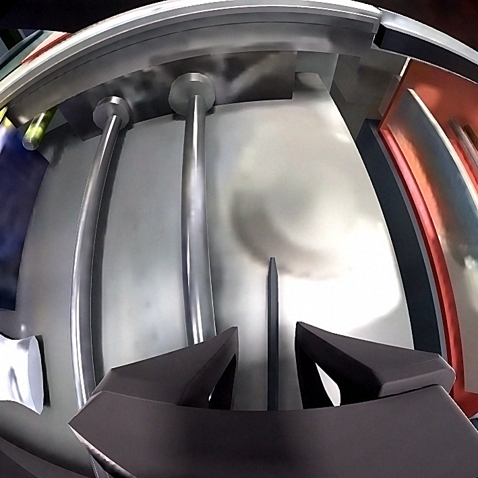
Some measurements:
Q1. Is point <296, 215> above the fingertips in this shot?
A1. Yes.

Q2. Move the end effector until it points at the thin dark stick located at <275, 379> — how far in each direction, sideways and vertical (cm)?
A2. 0.6 cm to the right, then 3.7 cm down.

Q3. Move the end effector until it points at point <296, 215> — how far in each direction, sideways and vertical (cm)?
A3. 2.3 cm to the right, then 5.2 cm up.

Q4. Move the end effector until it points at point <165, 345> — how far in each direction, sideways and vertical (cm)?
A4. 6.5 cm to the left, then 2.6 cm down.

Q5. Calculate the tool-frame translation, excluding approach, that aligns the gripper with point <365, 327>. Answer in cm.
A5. 6.7 cm to the right, then 1.6 cm down.

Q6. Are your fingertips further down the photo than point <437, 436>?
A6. No.

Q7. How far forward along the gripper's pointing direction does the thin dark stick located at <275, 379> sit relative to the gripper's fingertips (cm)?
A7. Roughly 0.9 cm.

